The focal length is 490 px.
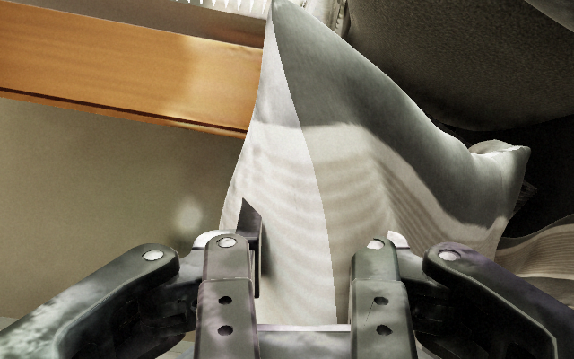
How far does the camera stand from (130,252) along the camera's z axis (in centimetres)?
12.5

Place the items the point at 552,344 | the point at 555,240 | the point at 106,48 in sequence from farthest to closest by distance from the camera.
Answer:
the point at 106,48, the point at 555,240, the point at 552,344

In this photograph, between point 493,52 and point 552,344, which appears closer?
point 552,344

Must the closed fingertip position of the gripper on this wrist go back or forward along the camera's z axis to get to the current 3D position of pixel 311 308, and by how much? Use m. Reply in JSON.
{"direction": "back", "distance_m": 0.048}

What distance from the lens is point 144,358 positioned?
4.79 inches

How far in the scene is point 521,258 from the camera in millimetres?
676

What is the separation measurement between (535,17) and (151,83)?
52.85 inches

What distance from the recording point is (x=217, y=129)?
169.9 cm

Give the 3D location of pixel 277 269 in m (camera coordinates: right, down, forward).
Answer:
(-0.003, 0.026, 0.143)

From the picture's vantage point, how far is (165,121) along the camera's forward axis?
1.68m

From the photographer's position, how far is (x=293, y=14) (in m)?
0.14

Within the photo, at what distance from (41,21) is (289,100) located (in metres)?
1.84

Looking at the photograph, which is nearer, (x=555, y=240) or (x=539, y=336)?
(x=539, y=336)

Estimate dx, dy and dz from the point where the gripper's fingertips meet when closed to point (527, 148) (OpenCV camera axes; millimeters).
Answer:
(217, -41, 273)

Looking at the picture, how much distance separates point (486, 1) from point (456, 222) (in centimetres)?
43.6

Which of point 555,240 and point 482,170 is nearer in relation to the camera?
point 482,170

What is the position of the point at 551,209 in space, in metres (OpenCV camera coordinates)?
(0.423, 0.048, 0.781)

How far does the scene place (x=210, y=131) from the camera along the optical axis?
5.557ft

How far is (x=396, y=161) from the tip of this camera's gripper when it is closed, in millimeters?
41

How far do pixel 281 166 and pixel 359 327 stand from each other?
5.5cm

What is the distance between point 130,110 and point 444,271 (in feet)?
5.54

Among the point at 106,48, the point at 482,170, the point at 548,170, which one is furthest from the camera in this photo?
the point at 106,48

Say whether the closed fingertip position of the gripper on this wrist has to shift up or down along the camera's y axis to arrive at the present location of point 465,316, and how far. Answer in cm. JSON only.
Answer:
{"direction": "down", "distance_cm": 2.4}

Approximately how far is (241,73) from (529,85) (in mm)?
1179

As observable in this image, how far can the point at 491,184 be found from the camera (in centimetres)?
29.1

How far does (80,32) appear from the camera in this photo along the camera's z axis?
1689 mm

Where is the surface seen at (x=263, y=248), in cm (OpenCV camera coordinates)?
(-0.7, 2.1, 15.1)
